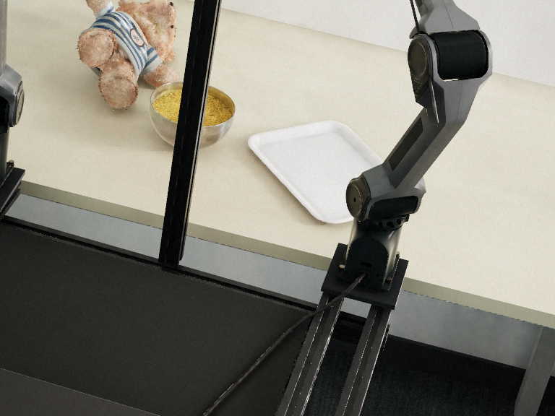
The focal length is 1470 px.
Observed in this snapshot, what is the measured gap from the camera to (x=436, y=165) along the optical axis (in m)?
2.50

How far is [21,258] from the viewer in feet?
6.96

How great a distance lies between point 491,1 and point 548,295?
27.53 inches

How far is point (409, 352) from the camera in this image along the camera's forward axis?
319.3cm

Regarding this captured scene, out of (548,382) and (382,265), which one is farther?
(548,382)

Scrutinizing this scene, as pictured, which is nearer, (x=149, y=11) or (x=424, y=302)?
(x=149, y=11)

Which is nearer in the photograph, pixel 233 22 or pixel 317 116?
pixel 317 116

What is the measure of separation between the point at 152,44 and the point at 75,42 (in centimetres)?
16.9

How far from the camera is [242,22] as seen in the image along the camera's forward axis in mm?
2801

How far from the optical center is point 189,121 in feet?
6.66

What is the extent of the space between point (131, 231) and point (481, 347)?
0.80 m

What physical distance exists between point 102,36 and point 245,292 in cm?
53.3

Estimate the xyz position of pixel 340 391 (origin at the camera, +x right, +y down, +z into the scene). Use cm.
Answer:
(13.3, 38.9, 312.2)

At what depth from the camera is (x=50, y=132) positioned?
239.4 centimetres

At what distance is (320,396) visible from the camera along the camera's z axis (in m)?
3.10

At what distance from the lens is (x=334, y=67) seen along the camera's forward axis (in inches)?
106.94

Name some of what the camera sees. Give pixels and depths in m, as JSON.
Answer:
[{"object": "white tray", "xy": [328, 157], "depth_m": 2.459}, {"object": "teddy bear", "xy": [124, 45], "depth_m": 2.483}]

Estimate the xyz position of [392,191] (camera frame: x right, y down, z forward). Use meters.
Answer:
(0.159, -0.023, 2.046)
